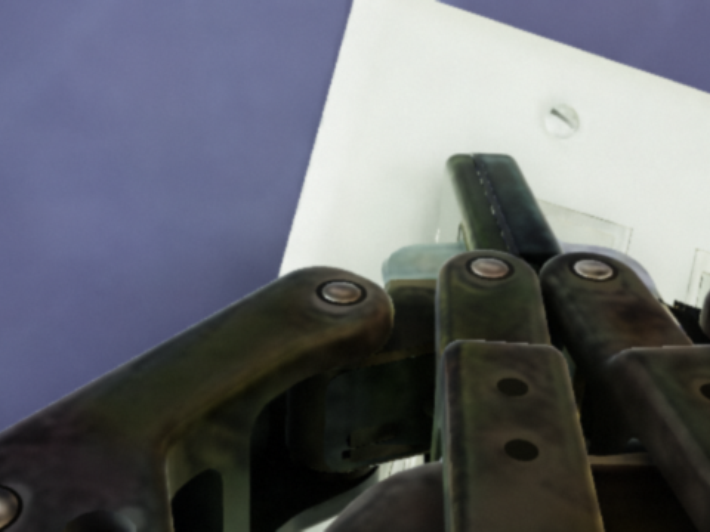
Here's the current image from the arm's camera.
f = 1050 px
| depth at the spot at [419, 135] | 18 cm |
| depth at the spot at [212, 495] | 11 cm |
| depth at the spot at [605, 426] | 11 cm |
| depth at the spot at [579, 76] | 19 cm |
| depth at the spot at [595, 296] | 12 cm |
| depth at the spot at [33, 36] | 17 cm |
